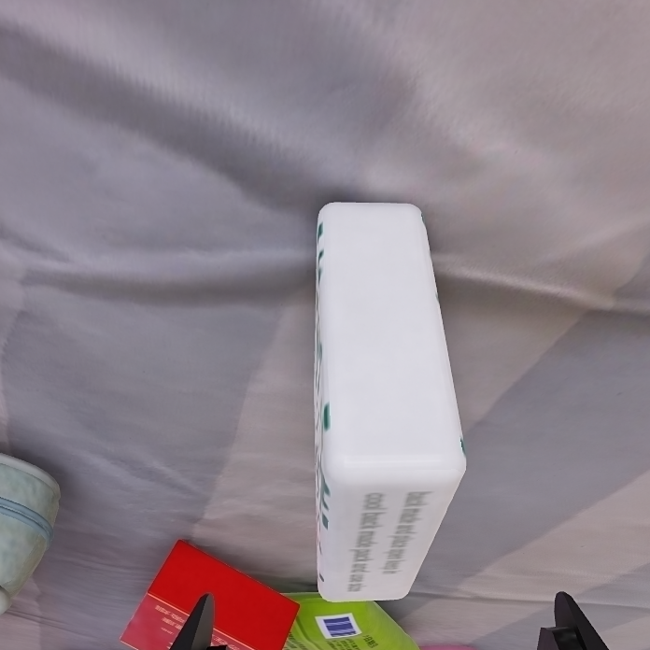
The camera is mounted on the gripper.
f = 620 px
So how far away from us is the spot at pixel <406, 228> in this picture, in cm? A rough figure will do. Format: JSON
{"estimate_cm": 10}

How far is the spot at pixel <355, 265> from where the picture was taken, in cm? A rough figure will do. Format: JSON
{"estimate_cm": 9}

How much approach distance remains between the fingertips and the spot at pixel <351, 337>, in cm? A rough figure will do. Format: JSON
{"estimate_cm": 1}

